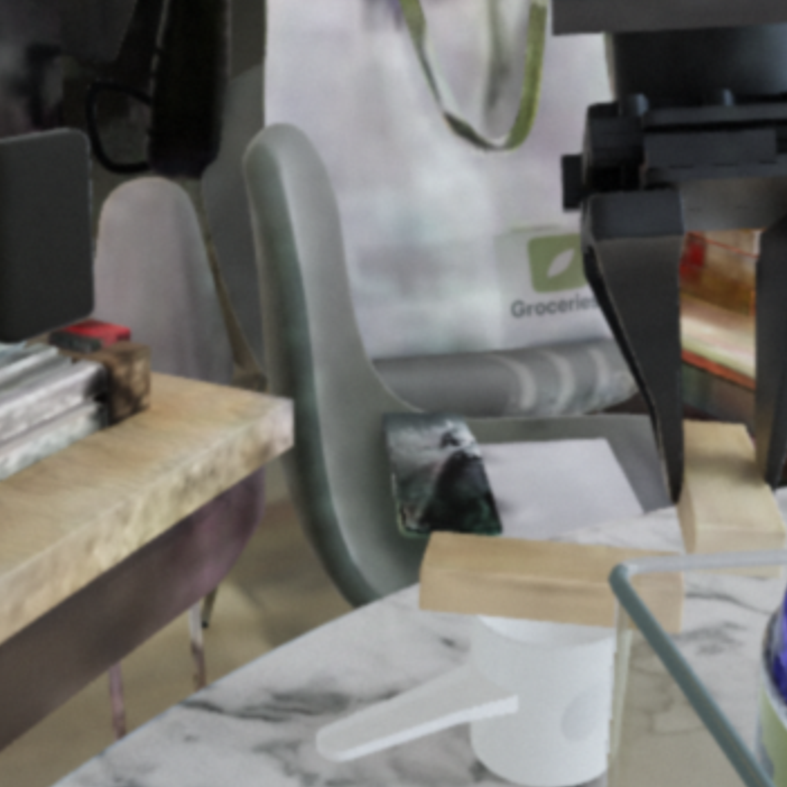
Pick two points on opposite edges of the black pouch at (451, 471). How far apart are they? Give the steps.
Actual span ≈ 9.1 cm
Endpoints: (392, 483), (484, 466)
Apparent span = √((484 - 392)² + (483 - 466)²) = 94 px
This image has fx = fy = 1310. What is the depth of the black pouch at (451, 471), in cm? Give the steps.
Distance = focal length × actual span / apparent span = 1310 × 9.1 / 94 = 126.8 cm
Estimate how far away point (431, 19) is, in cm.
150.1
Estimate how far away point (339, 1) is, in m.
1.435
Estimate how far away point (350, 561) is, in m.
1.008
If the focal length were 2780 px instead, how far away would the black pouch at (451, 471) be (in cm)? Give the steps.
Distance = focal length × actual span / apparent span = 2780 × 9.1 / 94 = 269.1 cm
